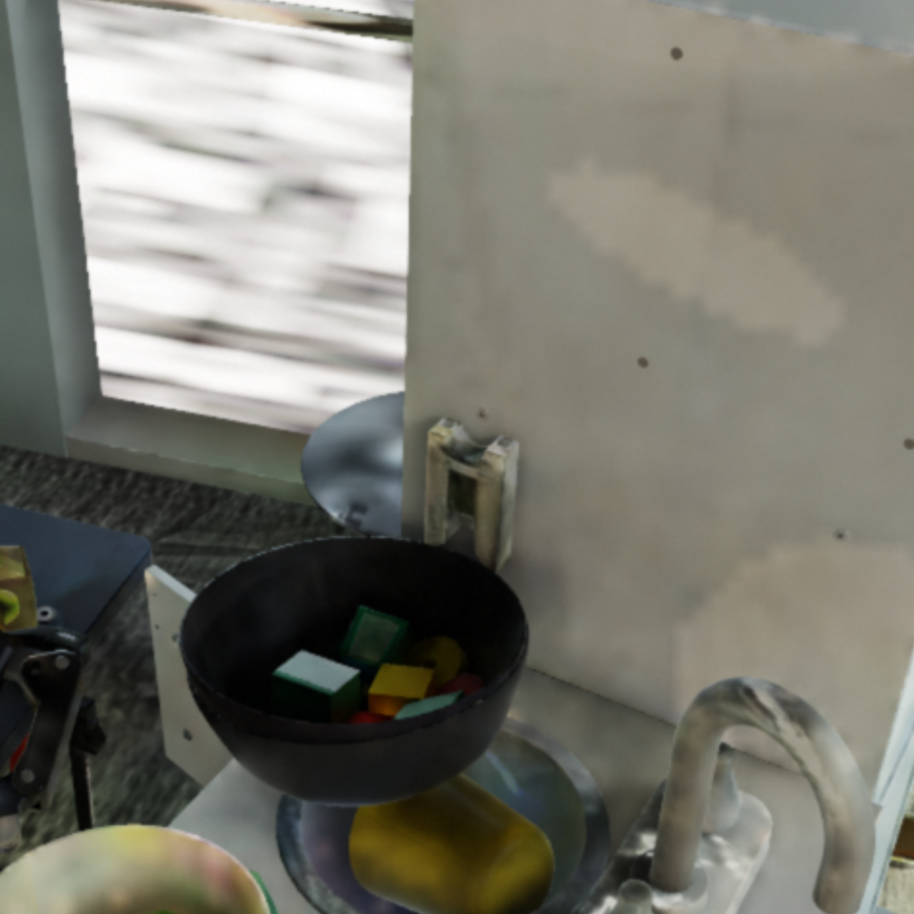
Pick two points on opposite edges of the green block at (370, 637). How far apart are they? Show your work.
Actual size ≈ 3.4 cm
Edges: (349, 624), (403, 659)
Apparent size = sqrt((403 - 349)^2 + (659 - 624)^2) = 64 px
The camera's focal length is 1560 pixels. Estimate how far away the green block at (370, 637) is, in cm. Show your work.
Depth = focal length * actual size / apparent size = 1560 * 3.4 / 64 = 82.9 cm
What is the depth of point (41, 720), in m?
0.60
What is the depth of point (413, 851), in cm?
75.7
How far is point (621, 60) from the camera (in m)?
0.66
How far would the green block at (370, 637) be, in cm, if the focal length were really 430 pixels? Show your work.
Depth = focal length * actual size / apparent size = 430 * 3.4 / 64 = 22.8 cm
